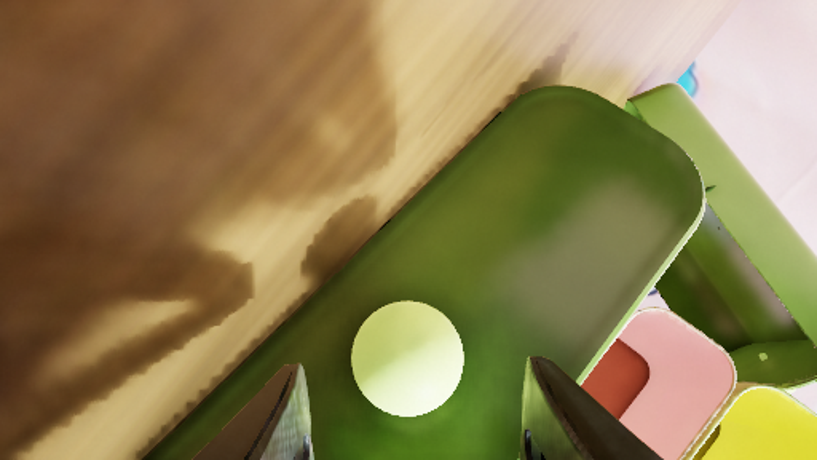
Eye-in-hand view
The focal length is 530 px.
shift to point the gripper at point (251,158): 2.5cm left, 4.3cm up.
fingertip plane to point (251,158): 0.7cm.
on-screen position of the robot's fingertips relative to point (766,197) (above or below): Below.
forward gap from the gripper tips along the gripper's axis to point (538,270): 4.4cm.
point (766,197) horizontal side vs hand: Right.
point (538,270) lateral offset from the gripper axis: 3.4cm right.
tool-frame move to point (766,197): 22.2cm right, 6.6cm down, 21.5cm forward.
